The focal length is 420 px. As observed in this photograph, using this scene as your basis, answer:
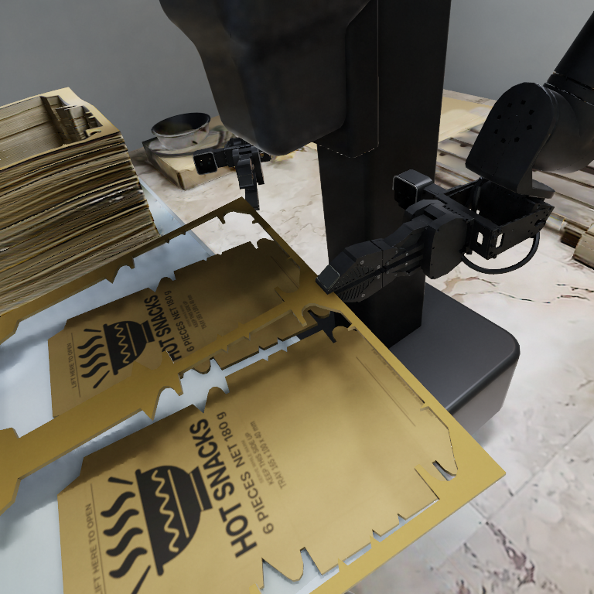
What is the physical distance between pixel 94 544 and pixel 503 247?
1.703 feet

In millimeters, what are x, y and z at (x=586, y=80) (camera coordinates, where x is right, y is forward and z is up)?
(285, 415, 214)

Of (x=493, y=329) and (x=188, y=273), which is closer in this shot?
(x=188, y=273)

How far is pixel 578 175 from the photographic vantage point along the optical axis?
1.906 m

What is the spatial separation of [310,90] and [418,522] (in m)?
0.502

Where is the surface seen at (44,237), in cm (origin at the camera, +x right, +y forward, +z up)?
(-38.2, 63.8, 9.1)

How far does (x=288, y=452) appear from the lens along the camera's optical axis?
1.394 ft

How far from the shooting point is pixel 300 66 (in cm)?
52.4

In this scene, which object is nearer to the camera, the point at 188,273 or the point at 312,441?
the point at 312,441

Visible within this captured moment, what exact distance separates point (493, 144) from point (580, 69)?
9.8 cm

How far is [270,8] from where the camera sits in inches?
16.98

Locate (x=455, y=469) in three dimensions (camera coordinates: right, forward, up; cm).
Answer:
(14.7, 39.1, -16.0)

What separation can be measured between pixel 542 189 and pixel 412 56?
12.27 inches

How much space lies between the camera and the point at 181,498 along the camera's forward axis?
15.92 inches

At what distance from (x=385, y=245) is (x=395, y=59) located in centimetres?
32.7

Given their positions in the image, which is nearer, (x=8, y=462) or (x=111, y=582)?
(x=111, y=582)

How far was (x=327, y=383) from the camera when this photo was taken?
1.577 ft

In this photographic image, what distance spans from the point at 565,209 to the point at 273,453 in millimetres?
1800

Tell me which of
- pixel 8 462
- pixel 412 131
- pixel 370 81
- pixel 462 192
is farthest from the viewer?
pixel 412 131

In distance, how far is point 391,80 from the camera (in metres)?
0.635

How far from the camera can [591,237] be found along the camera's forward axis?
1579mm

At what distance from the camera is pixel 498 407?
3.606 ft

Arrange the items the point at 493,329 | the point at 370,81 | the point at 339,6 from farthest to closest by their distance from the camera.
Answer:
the point at 493,329 > the point at 370,81 > the point at 339,6
